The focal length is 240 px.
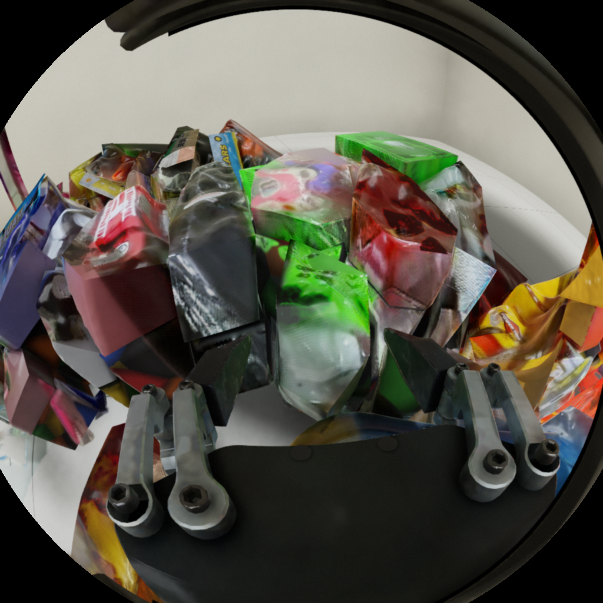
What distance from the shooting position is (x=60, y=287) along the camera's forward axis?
6.20 inches

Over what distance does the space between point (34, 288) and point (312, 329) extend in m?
0.306

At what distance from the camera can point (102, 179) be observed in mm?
344

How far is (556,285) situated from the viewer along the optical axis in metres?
0.184

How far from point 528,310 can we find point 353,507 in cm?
33.1

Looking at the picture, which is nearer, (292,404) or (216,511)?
(216,511)

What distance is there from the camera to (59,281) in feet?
0.514

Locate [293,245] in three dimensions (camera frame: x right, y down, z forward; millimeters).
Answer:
(-7, -47, 196)

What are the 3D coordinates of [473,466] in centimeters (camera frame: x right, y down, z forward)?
(3.1, 2.9, 2.7)

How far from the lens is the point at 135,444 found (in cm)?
3.5

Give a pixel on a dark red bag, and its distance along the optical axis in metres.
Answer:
(394, 228), 0.166 metres

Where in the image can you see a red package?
[109,247]

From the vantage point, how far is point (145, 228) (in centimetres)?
18.6

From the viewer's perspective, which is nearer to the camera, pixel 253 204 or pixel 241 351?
pixel 241 351

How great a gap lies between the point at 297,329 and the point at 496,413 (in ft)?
0.540

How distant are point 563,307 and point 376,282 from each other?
18.2 cm

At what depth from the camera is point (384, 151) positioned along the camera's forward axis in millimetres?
217

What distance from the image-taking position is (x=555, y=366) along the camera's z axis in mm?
120

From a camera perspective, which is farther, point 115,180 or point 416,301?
point 115,180
